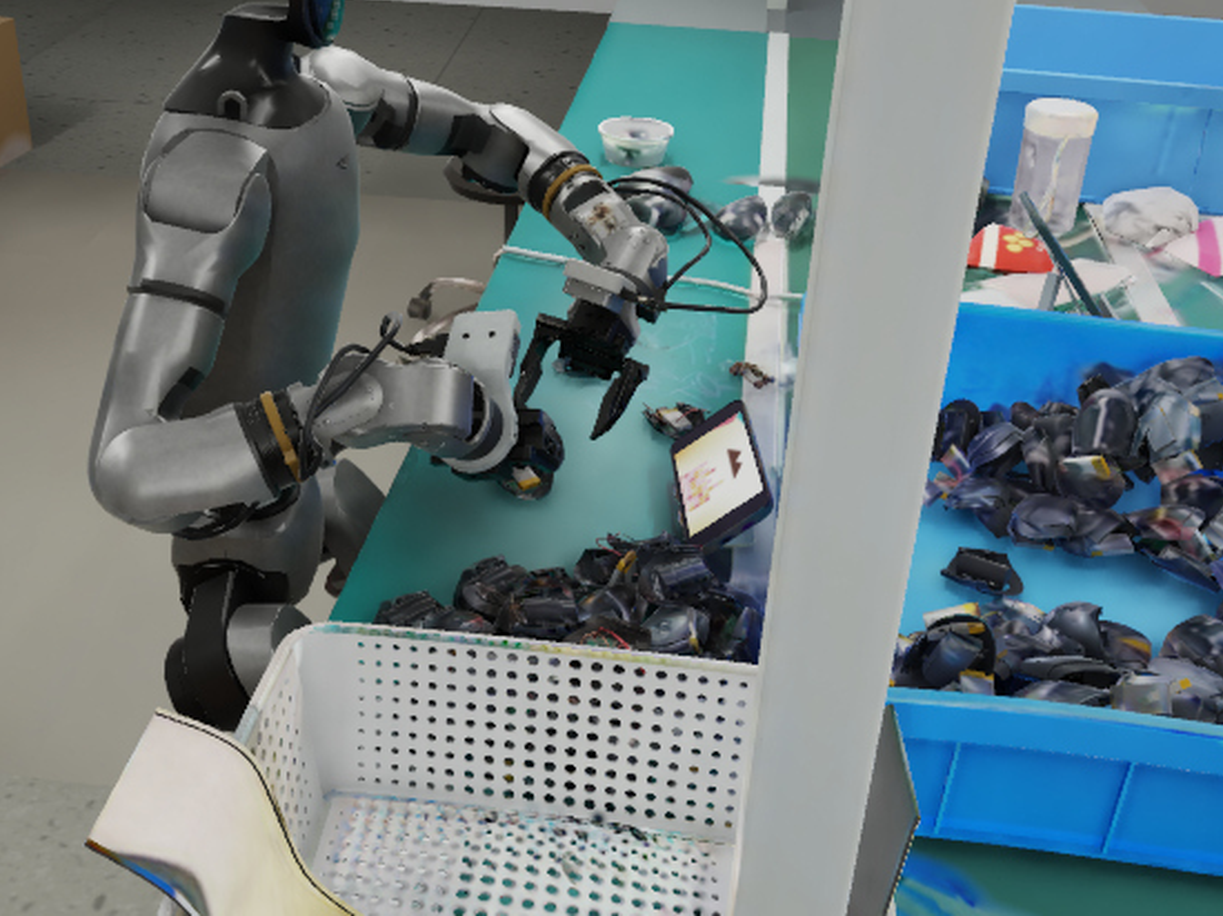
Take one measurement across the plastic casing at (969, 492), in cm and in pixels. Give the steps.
Real size ≈ 5.2 cm
Endpoints: (947, 494), (1009, 491)
Size in pixels = sqrt((1009 - 947)^2 + (494 - 491)^2) = 62 px
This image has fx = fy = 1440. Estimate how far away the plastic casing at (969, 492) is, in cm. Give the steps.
Depth = focal length * real size / size in pixels = 1440 * 5.2 / 62 = 120.8 cm
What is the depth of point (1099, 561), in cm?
119.5
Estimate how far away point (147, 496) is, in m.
0.899
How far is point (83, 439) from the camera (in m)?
2.749
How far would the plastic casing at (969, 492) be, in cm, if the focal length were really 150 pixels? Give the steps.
Depth = focal length * real size / size in pixels = 150 * 5.2 / 62 = 12.6 cm
